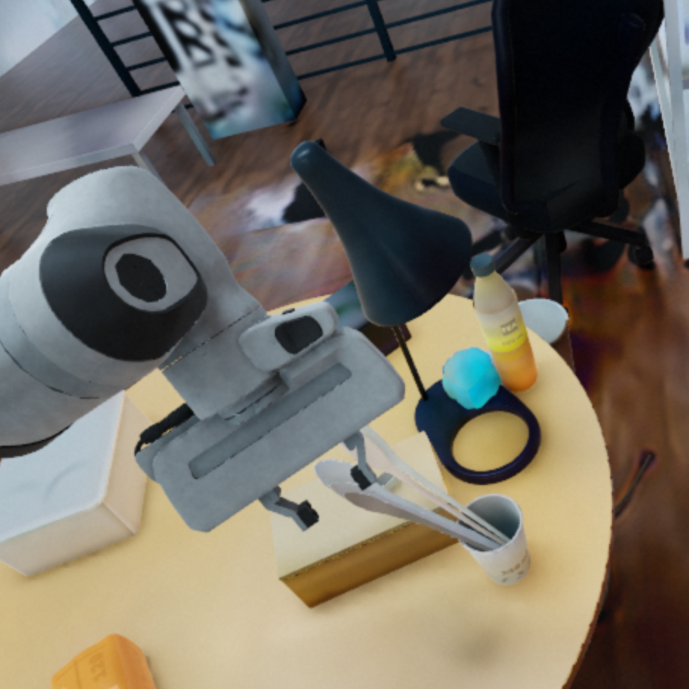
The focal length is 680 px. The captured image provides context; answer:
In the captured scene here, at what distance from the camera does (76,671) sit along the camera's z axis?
88.3cm

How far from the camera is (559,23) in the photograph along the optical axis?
4.811 feet

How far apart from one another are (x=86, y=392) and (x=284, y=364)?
13.1 cm

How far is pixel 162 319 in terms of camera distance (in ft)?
1.452

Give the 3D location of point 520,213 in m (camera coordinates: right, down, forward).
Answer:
(0.505, -0.357, 1.877)

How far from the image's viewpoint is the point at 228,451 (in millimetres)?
549

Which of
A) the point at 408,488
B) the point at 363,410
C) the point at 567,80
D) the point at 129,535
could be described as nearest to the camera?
the point at 363,410

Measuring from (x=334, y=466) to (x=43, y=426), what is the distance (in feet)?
1.038

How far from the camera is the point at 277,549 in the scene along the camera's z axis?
2.849 ft

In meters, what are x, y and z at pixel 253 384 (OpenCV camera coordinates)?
(-0.059, 0.032, 0.515)

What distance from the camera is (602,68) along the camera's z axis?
154.3 cm

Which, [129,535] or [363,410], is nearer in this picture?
[363,410]

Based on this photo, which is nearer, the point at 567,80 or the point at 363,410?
the point at 363,410

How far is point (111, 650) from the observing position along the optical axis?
891mm

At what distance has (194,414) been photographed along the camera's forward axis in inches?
22.01

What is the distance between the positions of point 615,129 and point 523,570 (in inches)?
51.84

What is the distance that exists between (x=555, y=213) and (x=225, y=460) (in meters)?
1.512
